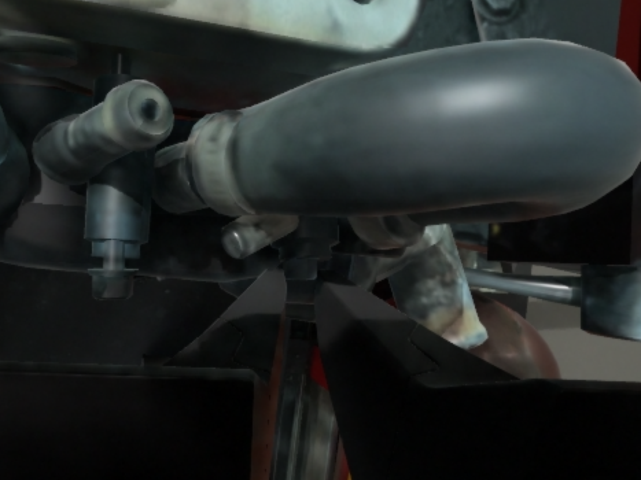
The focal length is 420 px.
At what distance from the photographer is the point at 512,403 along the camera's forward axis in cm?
4.1

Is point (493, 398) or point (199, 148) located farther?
point (199, 148)

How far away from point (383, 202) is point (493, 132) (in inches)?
0.65

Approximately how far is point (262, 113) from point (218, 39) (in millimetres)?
15

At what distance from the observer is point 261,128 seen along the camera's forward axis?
0.07 meters

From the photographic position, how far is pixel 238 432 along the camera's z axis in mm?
34

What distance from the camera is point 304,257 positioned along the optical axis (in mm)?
101

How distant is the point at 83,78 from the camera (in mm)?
94

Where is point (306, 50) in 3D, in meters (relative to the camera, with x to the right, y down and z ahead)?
(-0.003, -0.034, 0.076)

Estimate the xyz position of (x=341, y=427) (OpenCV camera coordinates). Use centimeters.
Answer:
(0.3, 3.7, 8.6)

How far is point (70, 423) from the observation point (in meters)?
0.03

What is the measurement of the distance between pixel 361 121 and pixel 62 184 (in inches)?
2.62

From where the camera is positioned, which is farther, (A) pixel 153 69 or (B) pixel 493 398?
(A) pixel 153 69

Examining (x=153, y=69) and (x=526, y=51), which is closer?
(x=526, y=51)

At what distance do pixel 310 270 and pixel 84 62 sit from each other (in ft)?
0.23

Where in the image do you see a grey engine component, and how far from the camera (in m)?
(382, 137), 0.058 m

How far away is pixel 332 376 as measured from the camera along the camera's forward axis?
0.09 meters

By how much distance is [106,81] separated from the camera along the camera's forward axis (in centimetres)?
8.2
